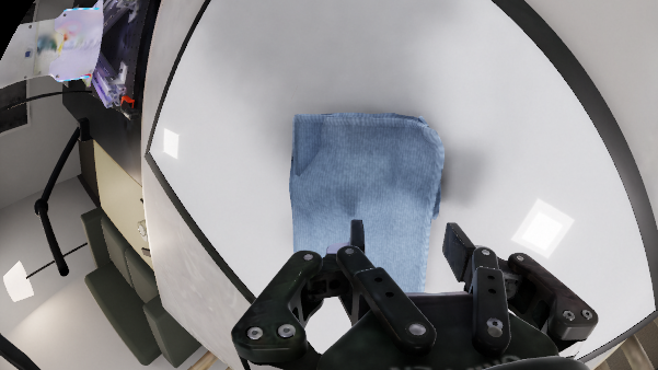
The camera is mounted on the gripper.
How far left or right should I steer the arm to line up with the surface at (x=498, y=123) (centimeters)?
7cm right.
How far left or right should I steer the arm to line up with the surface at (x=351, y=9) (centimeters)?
3cm left.
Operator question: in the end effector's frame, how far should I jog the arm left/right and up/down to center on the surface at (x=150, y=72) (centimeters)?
35cm left, 17cm up.
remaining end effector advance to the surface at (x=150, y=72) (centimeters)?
19cm.
